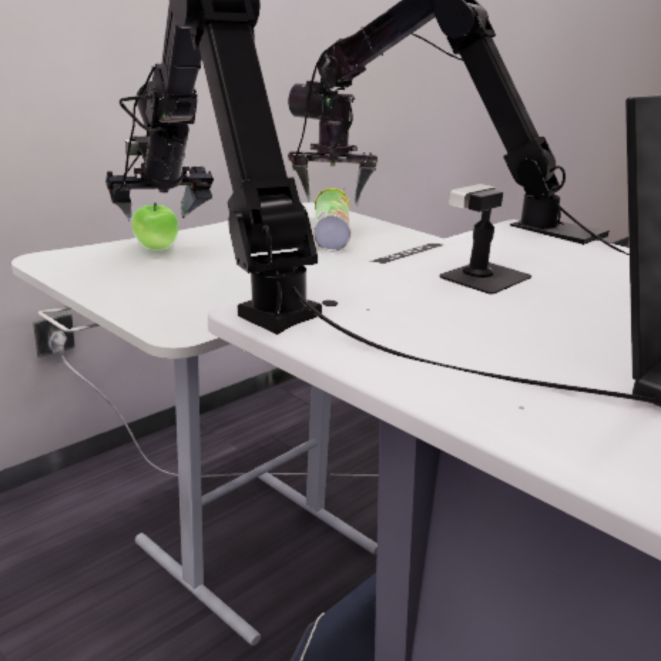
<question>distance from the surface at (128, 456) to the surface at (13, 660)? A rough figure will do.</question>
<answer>Approx. 0.6 meters.</answer>
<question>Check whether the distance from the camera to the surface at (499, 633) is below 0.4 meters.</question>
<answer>Nope.</answer>
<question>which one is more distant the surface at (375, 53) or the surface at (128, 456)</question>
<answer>The surface at (128, 456).</answer>
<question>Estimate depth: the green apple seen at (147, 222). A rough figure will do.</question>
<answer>Approx. 1.2 meters.</answer>
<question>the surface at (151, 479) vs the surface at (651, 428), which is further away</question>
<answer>The surface at (151, 479).</answer>
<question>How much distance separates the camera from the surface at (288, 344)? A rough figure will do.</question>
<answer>Approx. 0.7 meters.</answer>
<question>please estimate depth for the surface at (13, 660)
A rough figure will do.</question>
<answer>Approx. 1.2 meters.</answer>
